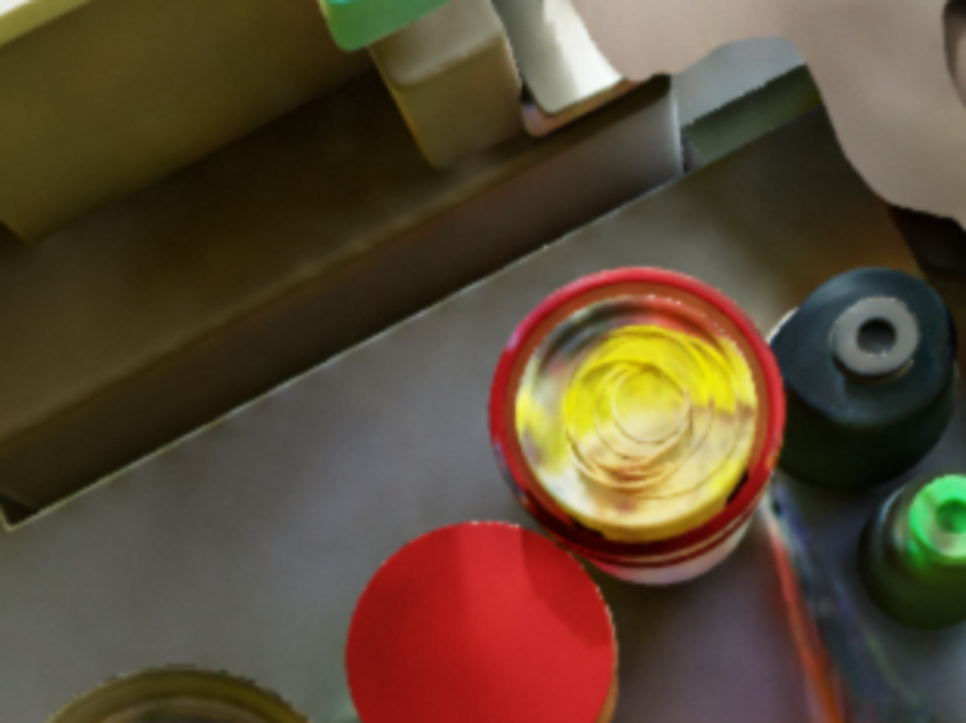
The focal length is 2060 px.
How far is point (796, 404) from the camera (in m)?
0.553
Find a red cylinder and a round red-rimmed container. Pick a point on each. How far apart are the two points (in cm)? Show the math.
Red cylinder: at (495, 625), depth ≈ 50.0 cm
Round red-rimmed container: at (610, 386), depth ≈ 49.9 cm
Difference across the image ≈ 6.4 cm
Depth difference = 50.0 - 49.9 = 0.1 cm
Distance = √(difference across the image² + depth difference²) = √(6.4² + 0.1²) = 6.4 cm
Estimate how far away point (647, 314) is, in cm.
50.1
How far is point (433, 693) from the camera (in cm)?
49.7
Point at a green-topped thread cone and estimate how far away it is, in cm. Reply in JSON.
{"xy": [933, 569], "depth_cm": 52.8}
